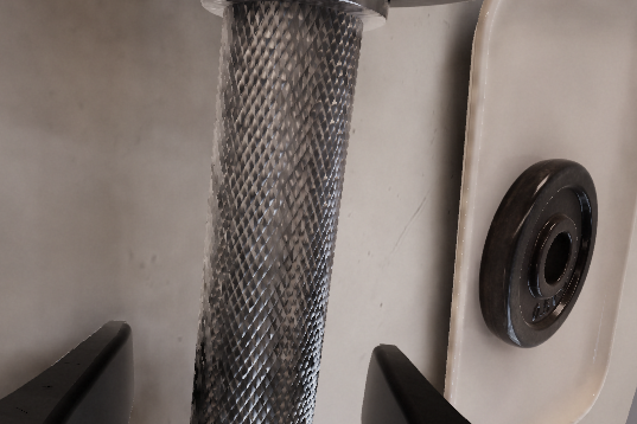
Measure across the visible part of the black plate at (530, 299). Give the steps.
Actual span ≈ 9.0 cm
Opposite edges: (511, 345), (564, 158)
Span in the image = √((564 - 511)² + (345 - 158)²) = 194 px
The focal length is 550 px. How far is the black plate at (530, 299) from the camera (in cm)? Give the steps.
Distance from the camera = focal length × actual span / span in the image = 550 × 9.0 / 194 = 25.5 cm
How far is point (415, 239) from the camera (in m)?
0.22
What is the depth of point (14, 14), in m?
0.11
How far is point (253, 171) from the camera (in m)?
0.09
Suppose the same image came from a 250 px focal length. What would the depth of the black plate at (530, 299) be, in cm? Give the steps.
Distance from the camera = focal length × actual span / span in the image = 250 × 9.0 / 194 = 11.6 cm
